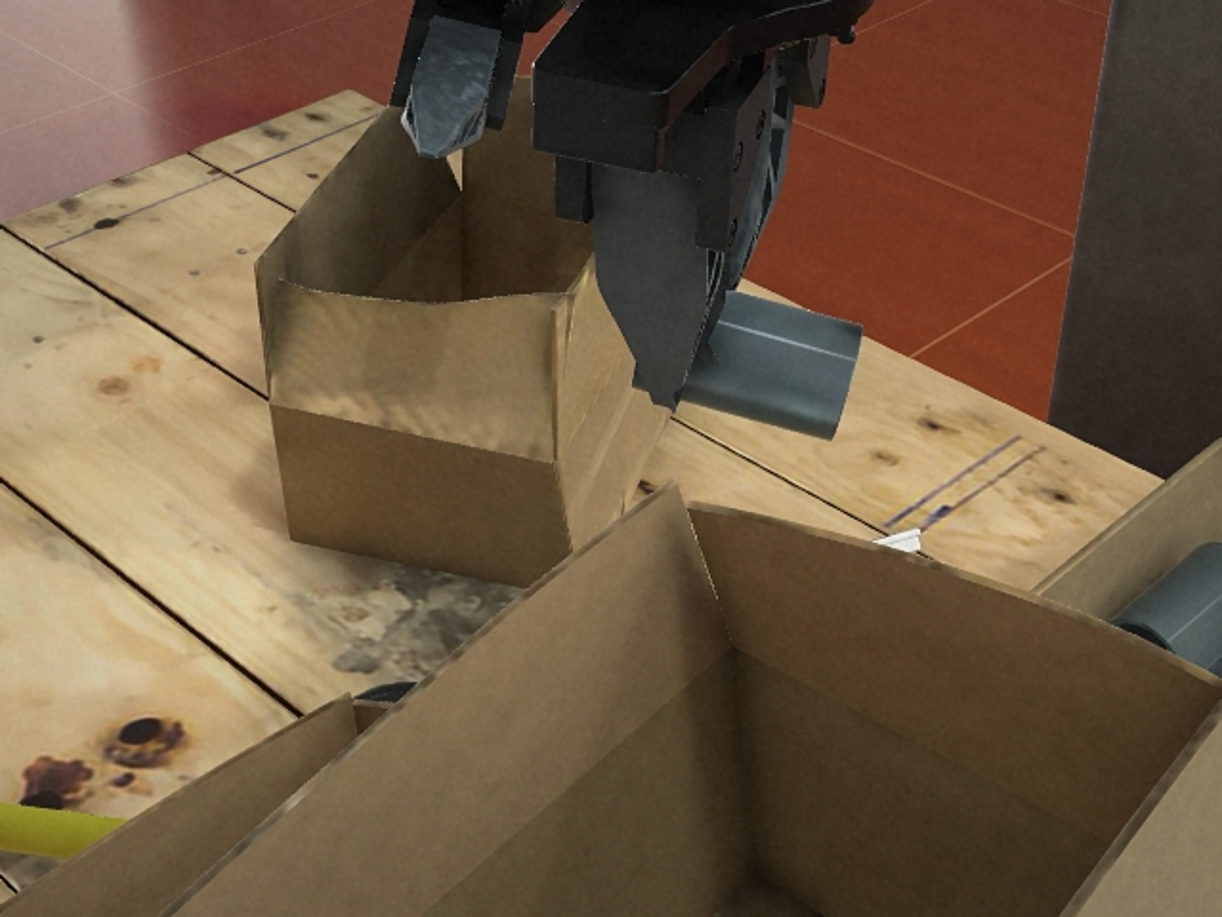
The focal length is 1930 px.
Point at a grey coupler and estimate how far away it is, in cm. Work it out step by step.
Position in the image: (797, 367)
Opposite edges: (756, 422), (787, 305)
Span in the image = √((787 − 756)² + (422 − 305)²) = 121 px
True span ≈ 2.8 cm
Distance = focal length × true span ÷ span in the image = 1930 × 2.8 ÷ 121 = 44.7 cm
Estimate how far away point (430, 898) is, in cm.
34.9
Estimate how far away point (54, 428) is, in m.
0.803
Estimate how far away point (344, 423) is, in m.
0.692
